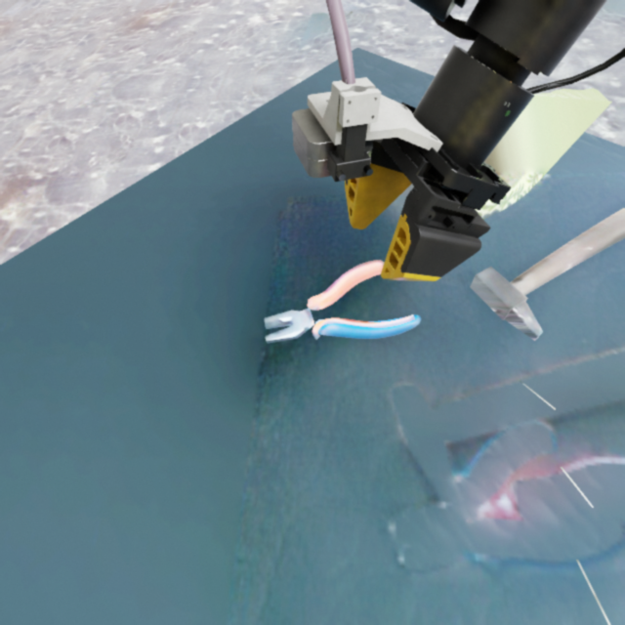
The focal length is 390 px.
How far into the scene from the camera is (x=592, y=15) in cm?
19.7

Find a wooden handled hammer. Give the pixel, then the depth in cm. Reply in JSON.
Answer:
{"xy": [590, 240], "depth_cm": 40.3}

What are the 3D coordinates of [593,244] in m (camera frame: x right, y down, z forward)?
(0.289, -0.070, 0.402)

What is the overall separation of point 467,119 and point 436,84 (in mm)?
31

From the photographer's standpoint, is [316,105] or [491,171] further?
[491,171]

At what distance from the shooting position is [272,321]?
39.7 centimetres

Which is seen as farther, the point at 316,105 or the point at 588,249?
the point at 588,249

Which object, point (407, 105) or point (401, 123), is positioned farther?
point (407, 105)

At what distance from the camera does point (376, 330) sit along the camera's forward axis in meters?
0.376

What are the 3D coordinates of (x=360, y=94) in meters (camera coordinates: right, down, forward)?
(0.023, -0.105, 0.188)

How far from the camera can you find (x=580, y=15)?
0.633ft

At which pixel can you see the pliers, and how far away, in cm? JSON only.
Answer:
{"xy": [336, 290], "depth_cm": 40.4}

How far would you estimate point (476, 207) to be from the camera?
0.244m

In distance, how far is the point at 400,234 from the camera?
0.869 ft

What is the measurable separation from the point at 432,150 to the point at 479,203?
0.045 m

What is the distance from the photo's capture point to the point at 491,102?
0.718 feet

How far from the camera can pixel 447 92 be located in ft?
0.744

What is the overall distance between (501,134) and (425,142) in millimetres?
52

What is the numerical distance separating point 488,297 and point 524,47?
232mm
